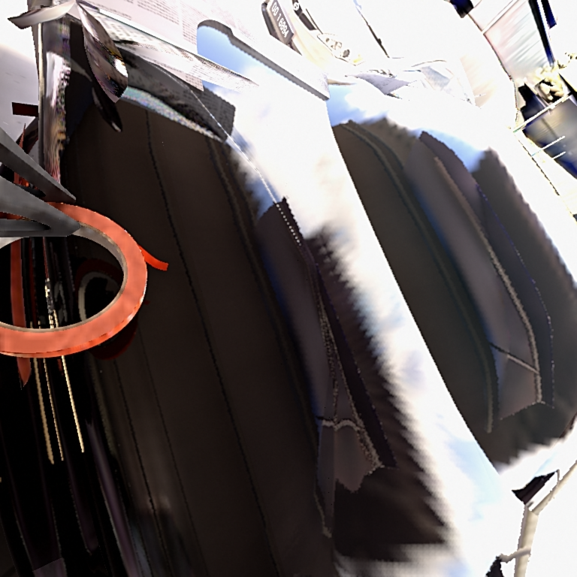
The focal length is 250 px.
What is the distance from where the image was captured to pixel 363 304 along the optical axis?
16.86 inches

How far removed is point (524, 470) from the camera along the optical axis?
1.748 ft

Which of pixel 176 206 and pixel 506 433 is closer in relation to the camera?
pixel 176 206

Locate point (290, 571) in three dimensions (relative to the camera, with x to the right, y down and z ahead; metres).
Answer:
(0.002, 0.240, 0.211)

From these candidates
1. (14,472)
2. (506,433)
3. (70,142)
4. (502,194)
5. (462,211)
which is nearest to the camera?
(70,142)

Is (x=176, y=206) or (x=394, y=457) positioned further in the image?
(x=394, y=457)

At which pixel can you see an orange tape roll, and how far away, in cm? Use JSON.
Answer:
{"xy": [104, 318], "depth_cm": 15.8}

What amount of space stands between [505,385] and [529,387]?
0.261 feet

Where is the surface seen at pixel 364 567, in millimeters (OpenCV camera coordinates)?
(78, 287, 256)

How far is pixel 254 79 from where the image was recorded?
48.2cm

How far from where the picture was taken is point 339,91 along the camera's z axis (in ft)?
2.367

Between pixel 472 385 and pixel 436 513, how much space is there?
0.882 feet

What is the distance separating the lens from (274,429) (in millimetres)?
250

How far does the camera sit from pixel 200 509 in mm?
192

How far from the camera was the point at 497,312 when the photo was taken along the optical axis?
0.596m

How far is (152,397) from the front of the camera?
0.203 metres

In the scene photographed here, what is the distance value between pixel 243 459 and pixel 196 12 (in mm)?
677

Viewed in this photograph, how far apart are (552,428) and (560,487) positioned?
0.511ft
